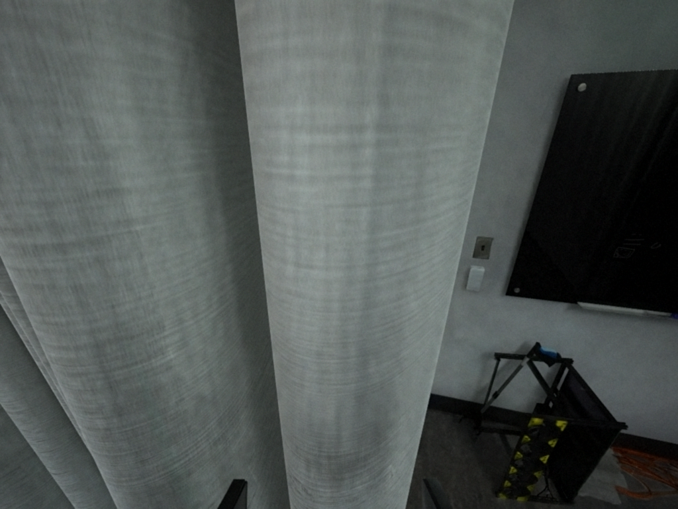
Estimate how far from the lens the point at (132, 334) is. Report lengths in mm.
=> 123 millimetres
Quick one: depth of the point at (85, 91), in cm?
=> 9.1 centimetres
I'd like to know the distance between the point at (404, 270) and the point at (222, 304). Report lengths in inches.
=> 4.2 inches
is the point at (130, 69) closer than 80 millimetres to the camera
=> no
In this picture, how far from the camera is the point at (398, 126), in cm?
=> 9.1 centimetres
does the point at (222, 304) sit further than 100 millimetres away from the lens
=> yes
